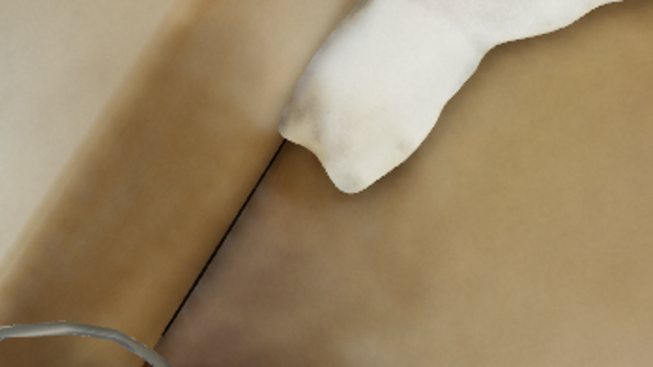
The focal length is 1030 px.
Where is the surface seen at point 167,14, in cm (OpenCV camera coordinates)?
(-7.5, -7.9, 47.9)

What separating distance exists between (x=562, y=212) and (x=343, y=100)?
0.527 ft

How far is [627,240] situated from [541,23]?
5.94 inches

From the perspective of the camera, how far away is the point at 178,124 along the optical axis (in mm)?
535

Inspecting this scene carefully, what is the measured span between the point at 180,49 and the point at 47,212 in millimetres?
98

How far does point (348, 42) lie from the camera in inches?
26.69

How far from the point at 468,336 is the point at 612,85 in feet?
0.63

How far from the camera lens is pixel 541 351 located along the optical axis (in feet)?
2.16

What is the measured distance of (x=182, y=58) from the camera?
1.624 ft

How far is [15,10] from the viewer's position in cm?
48.8

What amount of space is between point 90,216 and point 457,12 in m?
0.30

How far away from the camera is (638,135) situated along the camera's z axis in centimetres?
67.3

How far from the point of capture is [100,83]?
18.74 inches

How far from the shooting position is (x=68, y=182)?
472 millimetres

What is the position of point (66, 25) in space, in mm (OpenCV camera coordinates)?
(-123, -75, 483)

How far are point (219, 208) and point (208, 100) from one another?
0.15 m

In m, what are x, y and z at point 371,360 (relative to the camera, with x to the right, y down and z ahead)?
(0.029, 0.116, 0.680)

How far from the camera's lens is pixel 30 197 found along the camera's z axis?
0.47m
